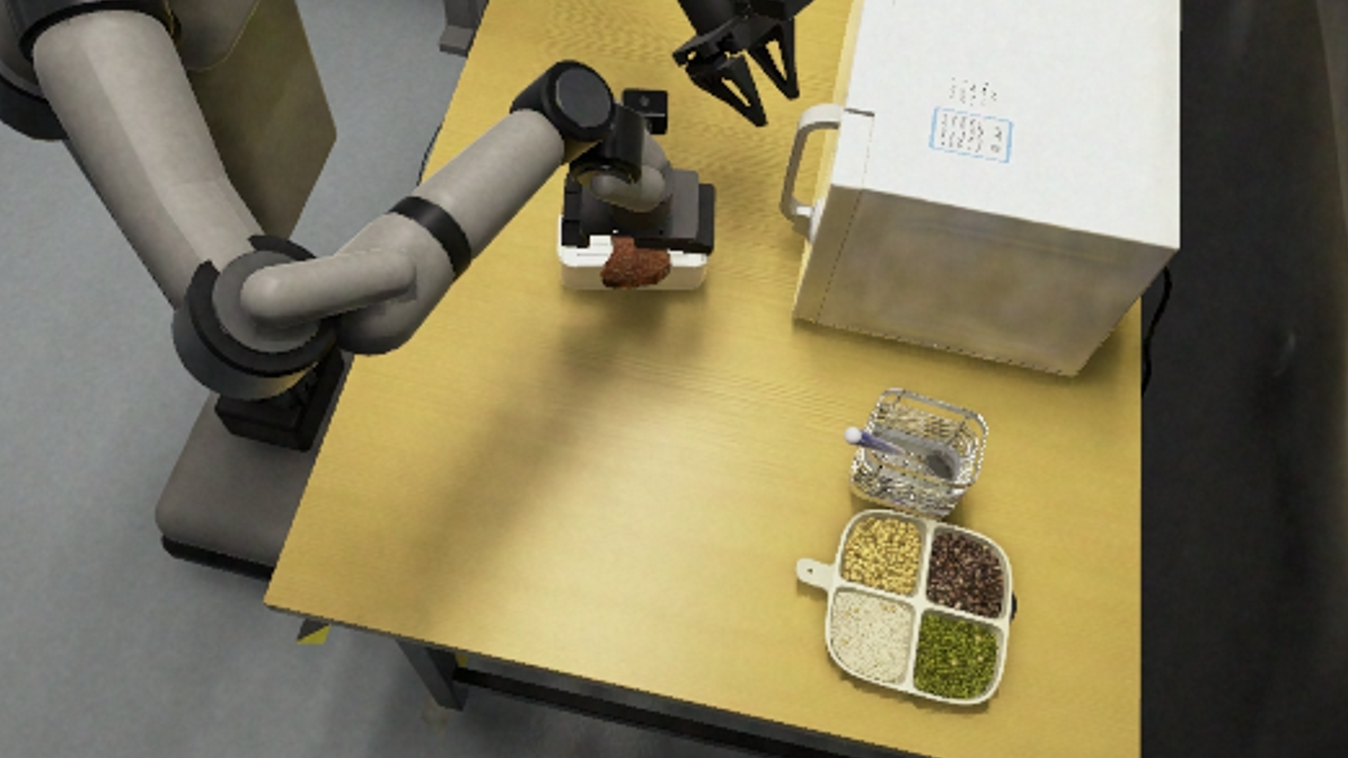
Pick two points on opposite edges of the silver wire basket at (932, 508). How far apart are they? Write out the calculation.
True size: about 11.1 cm
Opposite edges: (902, 509), (936, 400)
Apparent size = sqrt((936 - 902)^2 + (509 - 400)^2) = 114 px
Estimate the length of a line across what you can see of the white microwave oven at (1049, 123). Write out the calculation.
True size: about 30.1 cm
Opposite edges: (836, 81), (1179, 149)
Apparent size = sqrt((1179 - 836)^2 + (149 - 81)^2) = 350 px
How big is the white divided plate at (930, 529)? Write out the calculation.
True size: about 19.5 cm
Opposite edges: (796, 575), (1009, 628)
Apparent size = sqrt((1009 - 796)^2 + (628 - 575)^2) = 219 px
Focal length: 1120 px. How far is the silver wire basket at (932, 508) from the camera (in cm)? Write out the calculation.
Depth = focal length * true size / apparent size = 1120 * 11.1 / 114 = 109.1 cm
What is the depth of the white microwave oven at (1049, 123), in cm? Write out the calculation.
Depth = focal length * true size / apparent size = 1120 * 30.1 / 350 = 96.3 cm
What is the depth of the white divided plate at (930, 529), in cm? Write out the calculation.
Depth = focal length * true size / apparent size = 1120 * 19.5 / 219 = 99.7 cm
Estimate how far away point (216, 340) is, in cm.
63.5
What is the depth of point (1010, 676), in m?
1.013
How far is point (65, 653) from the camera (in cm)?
169.1
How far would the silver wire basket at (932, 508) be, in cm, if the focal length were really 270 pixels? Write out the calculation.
Depth = focal length * true size / apparent size = 270 * 11.1 / 114 = 26.3 cm
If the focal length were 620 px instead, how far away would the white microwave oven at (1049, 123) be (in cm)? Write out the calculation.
Depth = focal length * true size / apparent size = 620 * 30.1 / 350 = 53.3 cm
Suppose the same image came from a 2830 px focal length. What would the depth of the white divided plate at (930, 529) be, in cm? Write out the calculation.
Depth = focal length * true size / apparent size = 2830 * 19.5 / 219 = 252.0 cm
